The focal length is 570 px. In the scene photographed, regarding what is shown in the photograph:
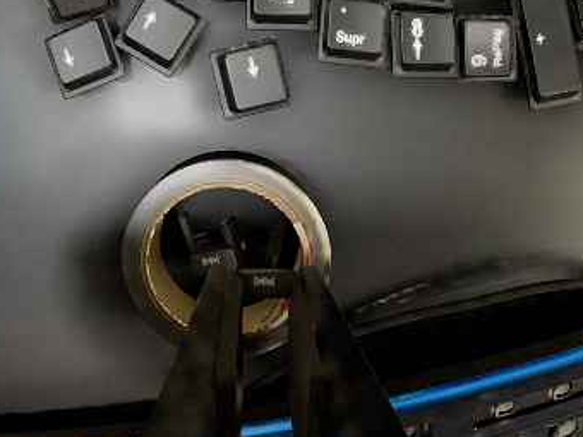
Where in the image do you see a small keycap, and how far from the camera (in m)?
(263, 280), 0.123 m

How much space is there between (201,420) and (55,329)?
0.110 meters

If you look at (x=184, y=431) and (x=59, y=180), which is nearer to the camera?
(x=184, y=431)

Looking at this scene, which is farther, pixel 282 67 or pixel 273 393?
pixel 273 393

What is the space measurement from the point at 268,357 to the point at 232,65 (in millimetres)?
83

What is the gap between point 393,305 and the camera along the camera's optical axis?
162 mm

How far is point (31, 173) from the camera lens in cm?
14.7

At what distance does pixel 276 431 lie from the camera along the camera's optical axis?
140 mm

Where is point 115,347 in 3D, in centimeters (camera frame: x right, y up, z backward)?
(-5.2, -3.8, -16.0)

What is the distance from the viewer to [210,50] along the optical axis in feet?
0.469

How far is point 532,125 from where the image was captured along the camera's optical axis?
6.02 inches

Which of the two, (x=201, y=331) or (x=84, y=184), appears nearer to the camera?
(x=201, y=331)

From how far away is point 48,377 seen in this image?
0.161 metres

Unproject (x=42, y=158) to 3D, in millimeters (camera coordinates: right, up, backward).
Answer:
(-69, 17, -146)

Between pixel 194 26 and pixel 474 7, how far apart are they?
0.249 ft

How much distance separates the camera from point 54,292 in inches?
6.10

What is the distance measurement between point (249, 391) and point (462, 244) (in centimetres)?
7.5

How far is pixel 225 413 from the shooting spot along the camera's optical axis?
79mm
